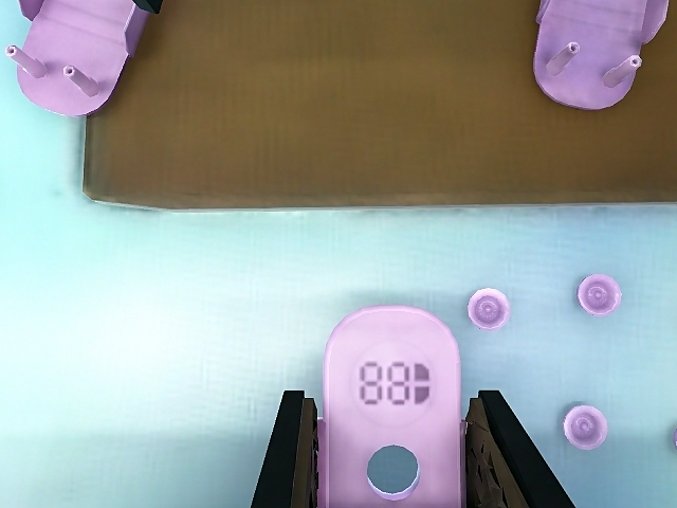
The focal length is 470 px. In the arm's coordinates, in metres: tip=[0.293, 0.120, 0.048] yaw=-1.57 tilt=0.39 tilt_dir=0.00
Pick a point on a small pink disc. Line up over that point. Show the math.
Small pink disc: at (600, 297)
Where the gripper would land: (377, 409)
Gap right in the image: about 0.061 m
Gap up in the image: about 0.030 m
Image right, in the arm's axes = (cos(yaw), sin(yaw)) = (cos(-1.57), sin(-1.57)) = (0.001, -1.000)
Image up, in the arm's axes = (-sin(yaw), cos(yaw)) = (1.000, 0.001)
Move = gap right * image right + gap up * image up = 0.061 * (0.001, -1.000) + 0.030 * (1.000, 0.001) = (0.030, -0.061) m
New position = tip + move = (0.293, 0.120) + (0.030, -0.061) = (0.323, 0.059) m
Distance to move = sqrt(0.030^2 + (-0.061)^2) = 0.068 m
Lined up before moving (within 0.02 m)? 0.068 >= 0.02, so no
